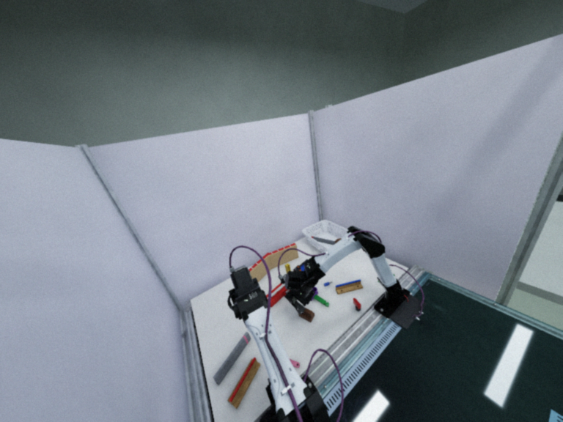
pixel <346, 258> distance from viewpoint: 1.181 meters
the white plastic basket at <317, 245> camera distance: 1.286 meters
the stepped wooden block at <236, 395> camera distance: 0.622 meters
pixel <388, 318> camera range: 0.791 meters
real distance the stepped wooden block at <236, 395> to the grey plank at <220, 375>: 0.096 meters
